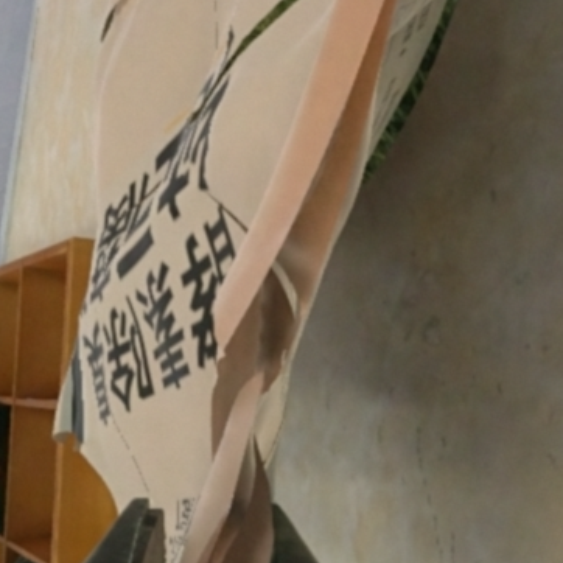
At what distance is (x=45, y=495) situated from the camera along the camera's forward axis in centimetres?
52.3

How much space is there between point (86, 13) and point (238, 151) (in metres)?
0.55

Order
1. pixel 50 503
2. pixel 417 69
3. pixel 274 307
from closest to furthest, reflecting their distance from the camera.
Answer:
1. pixel 274 307
2. pixel 417 69
3. pixel 50 503

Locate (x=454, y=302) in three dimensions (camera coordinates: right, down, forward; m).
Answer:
(0.056, 0.007, 0.289)

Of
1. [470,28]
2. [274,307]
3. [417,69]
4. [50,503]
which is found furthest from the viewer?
[50,503]

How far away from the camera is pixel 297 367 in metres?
0.36

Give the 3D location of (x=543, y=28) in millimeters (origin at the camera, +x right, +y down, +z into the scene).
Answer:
(77, -74, 270)

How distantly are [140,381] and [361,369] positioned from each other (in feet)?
0.51

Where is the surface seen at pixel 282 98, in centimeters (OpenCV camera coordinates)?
(0.0, -2.3, 11.1)

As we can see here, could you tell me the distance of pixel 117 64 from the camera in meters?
0.22

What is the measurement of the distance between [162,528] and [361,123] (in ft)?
0.26

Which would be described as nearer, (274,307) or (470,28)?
(274,307)

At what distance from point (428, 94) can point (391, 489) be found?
137 millimetres

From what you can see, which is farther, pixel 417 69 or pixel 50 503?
pixel 50 503

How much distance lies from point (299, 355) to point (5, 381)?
315 millimetres

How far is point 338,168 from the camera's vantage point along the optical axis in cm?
9.7

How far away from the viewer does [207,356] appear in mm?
148

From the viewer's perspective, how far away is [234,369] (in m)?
0.11

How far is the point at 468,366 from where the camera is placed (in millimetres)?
281

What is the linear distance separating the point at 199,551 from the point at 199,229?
6.2 centimetres

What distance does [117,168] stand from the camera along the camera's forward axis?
0.21 m

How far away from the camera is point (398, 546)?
29.9 cm

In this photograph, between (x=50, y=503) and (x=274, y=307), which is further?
(x=50, y=503)
